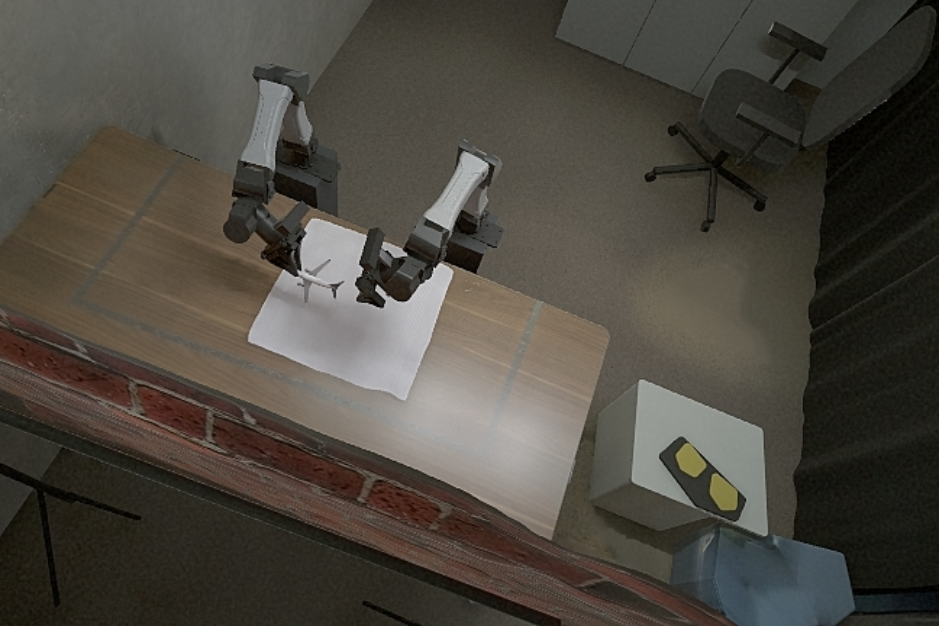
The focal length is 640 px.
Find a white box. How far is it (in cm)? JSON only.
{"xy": [629, 477], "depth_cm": 210.9}
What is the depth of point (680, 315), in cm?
289.9
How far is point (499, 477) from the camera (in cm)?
153.8
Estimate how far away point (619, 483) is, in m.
2.185
